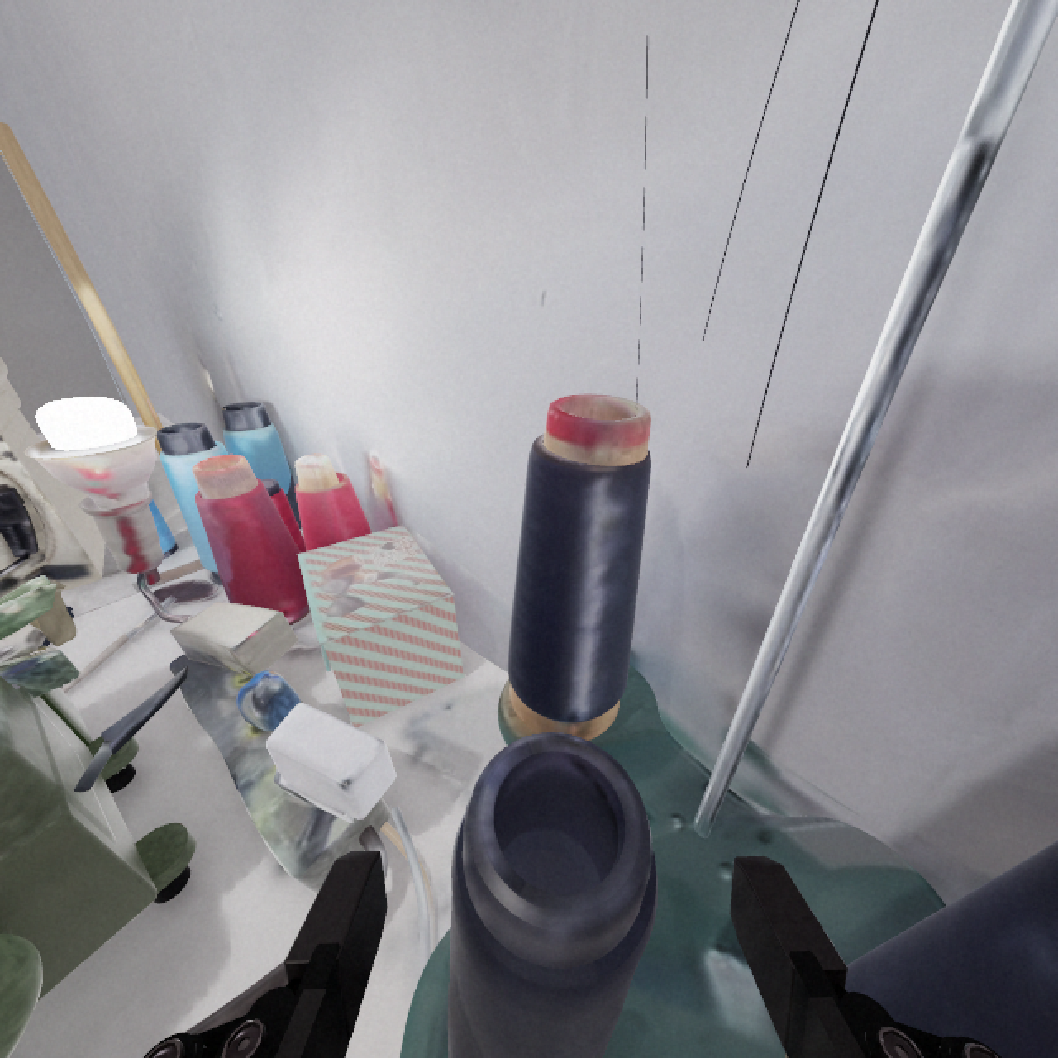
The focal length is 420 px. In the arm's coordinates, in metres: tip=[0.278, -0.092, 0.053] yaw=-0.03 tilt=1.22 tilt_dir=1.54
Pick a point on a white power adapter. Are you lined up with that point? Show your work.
White power adapter: at (319, 739)
Spot straight below the gripper: (550, 960)
Gap right in the picture ≈ -0.122 m
Gap up in the picture ≈ 0.101 m
Picture right, in the arm's axes = (cos(yaw), sin(yaw)) = (cos(-0.03), sin(-0.03)) = (1.000, -0.030)
Picture up, in the arm's axes = (-sin(yaw), cos(yaw)) = (0.030, 1.000)
Move = gap right × picture right + gap up × picture up = -0.122 × (1.000, -0.030) + 0.101 × (0.030, 1.000) = (-0.119, 0.105) m
Goal = tip + move = (0.278, -0.092) + (-0.119, 0.105) = (0.159, 0.013) m
Length of the move = √((-0.119)² + 0.105²) = 0.159 m
Lined up (within 0.02 m)? 0.159 ≥ 0.02, so no
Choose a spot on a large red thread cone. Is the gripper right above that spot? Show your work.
Large red thread cone: at (324, 516)
Spot straight below the gripper: (550, 960)
Gap right in the picture ≈ -0.197 m
Gap up in the picture ≈ 0.304 m
Picture right, in the arm's axes = (cos(yaw), sin(yaw)) = (cos(-0.03), sin(-0.03)) = (1.000, -0.030)
Picture up, in the arm's axes = (-sin(yaw), cos(yaw)) = (0.030, 1.000)
Move = gap right × picture right + gap up × picture up = -0.197 × (1.000, -0.030) + 0.304 × (0.030, 1.000) = (-0.188, 0.310) m
Goal = tip + move = (0.278, -0.092) + (-0.188, 0.310) = (0.090, 0.218) m
Length of the move = √((-0.188)² + 0.310²) = 0.363 m
Lined up (within 0.02 m)? 0.363 ≥ 0.02, so no
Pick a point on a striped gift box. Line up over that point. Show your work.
Striped gift box: at (399, 625)
Spot straight below the gripper: (550, 960)
Gap right in the picture ≈ -0.106 m
Gap up in the picture ≈ 0.201 m
Picture right, in the arm's axes = (cos(yaw), sin(yaw)) = (cos(-0.03), sin(-0.03)) = (1.000, -0.030)
Picture up, in the arm's axes = (-sin(yaw), cos(yaw)) = (0.030, 1.000)
Move = gap right × picture right + gap up × picture up = -0.106 × (1.000, -0.030) + 0.201 × (0.030, 1.000) = (-0.100, 0.204) m
Goal = tip + move = (0.278, -0.092) + (-0.100, 0.204) = (0.178, 0.112) m
Length of the move = √((-0.100)² + 0.204²) = 0.227 m
Lined up before moving (within 0.02 m)? 0.227 ≥ 0.02, so no
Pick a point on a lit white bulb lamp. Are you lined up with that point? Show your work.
Lit white bulb lamp: at (113, 483)
Spot straight below the gripper: (550, 960)
Gap right in the picture ≈ -0.306 m
Gap up in the picture ≈ 0.240 m
Picture right, in the arm's axes = (cos(yaw), sin(yaw)) = (cos(-0.03), sin(-0.03)) = (1.000, -0.030)
Picture up, in the arm's axes = (-sin(yaw), cos(yaw)) = (0.030, 1.000)
Move = gap right × picture right + gap up × picture up = -0.306 × (1.000, -0.030) + 0.240 × (0.030, 1.000) = (-0.299, 0.249) m
Goal = tip + move = (0.278, -0.092) + (-0.299, 0.249) = (-0.021, 0.157) m
Length of the move = √((-0.299)² + 0.249²) = 0.389 m
Lined up (within 0.02 m)? 0.389 ≥ 0.02, so no
